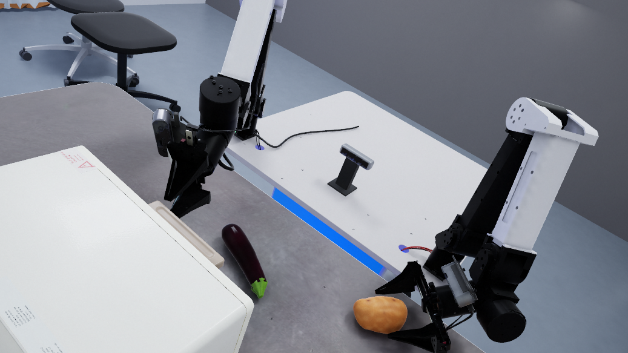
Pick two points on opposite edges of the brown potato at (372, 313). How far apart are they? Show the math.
True size ≈ 9.4 cm
Edges: (353, 312), (406, 316)
Size in the image = √((406 − 353)² + (316 − 312)²) = 53 px
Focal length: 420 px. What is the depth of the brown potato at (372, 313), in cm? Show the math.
Depth = focal length × true size / size in the image = 420 × 9.4 / 53 = 74.5 cm
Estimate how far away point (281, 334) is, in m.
0.700
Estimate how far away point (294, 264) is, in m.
0.831
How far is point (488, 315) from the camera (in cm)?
67.5
